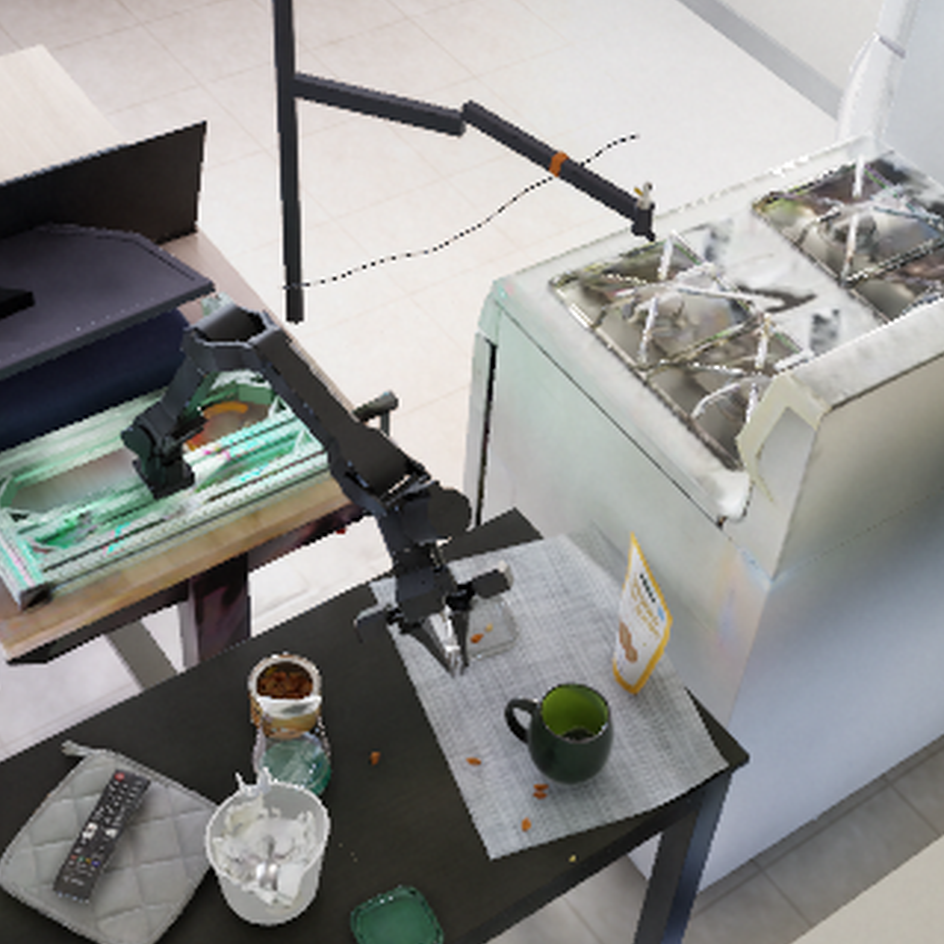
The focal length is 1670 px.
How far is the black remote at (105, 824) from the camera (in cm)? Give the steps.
Actual span ≈ 16.6 cm
Opposite edges: (68, 896), (133, 773)
Span in pixels = √((133 − 68)² + (896 − 773)²) = 139 px
Distance from the camera = focal length × actual span / span in pixels = 1670 × 16.6 / 139 = 199.4 cm
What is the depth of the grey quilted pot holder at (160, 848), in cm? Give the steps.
Actual span ≈ 21.1 cm
Opposite edges: (70, 929), (154, 773)
Span in pixels = √((154 − 70)² + (929 − 773)²) = 177 px
Distance from the camera = focal length × actual span / span in pixels = 1670 × 21.1 / 177 = 199.1 cm
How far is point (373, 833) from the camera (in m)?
1.979
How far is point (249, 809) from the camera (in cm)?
187.7
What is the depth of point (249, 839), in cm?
188.8
